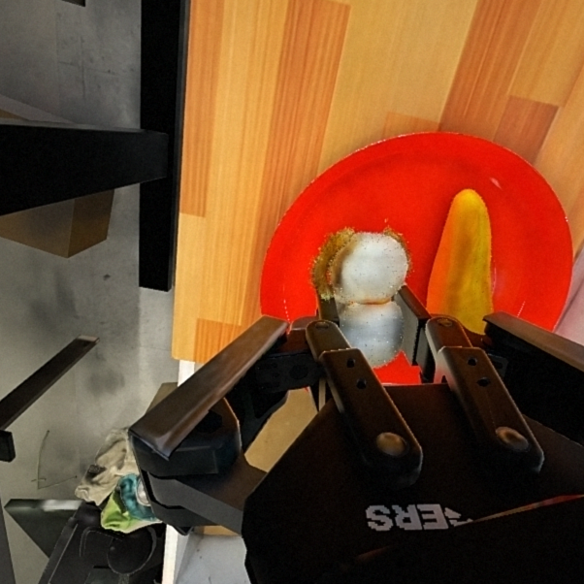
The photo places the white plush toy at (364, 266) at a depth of 14 cm.
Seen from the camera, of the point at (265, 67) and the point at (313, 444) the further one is the point at (265, 67).
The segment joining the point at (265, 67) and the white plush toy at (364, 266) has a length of 12 cm.
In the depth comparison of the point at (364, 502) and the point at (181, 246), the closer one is the point at (364, 502).
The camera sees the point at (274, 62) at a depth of 18 cm.
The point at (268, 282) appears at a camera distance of 21 cm.
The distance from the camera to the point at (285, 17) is 17 cm.
